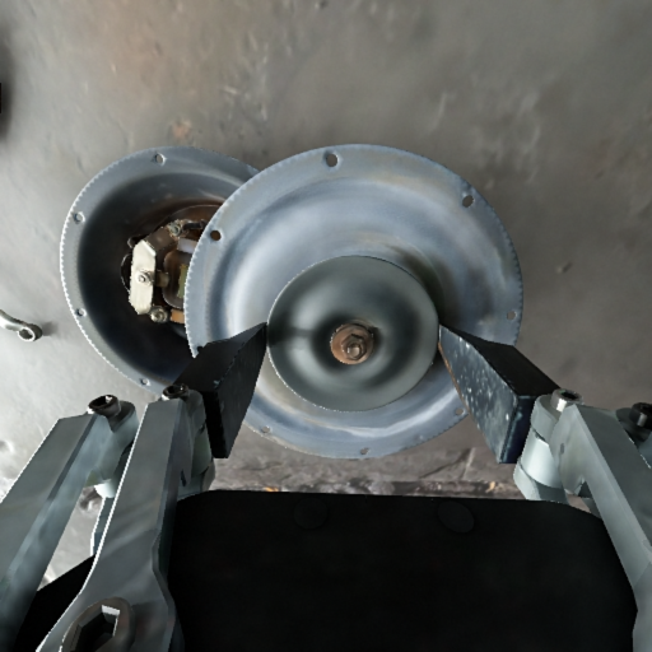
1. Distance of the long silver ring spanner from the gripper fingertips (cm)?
21.8 cm
